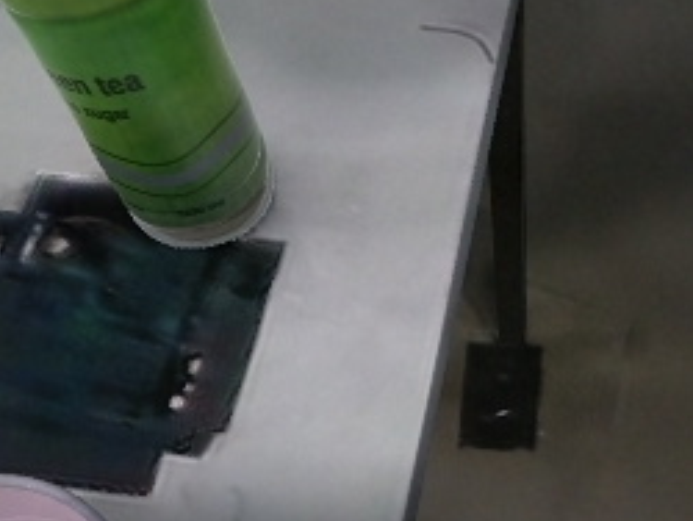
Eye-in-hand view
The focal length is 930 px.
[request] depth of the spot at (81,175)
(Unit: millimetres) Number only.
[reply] 454
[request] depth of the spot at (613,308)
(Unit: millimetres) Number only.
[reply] 1208
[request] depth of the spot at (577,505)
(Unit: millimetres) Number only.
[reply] 1076
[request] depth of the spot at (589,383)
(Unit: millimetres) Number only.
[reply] 1157
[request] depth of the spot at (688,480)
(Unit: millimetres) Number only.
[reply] 1067
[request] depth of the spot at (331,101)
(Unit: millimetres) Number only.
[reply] 456
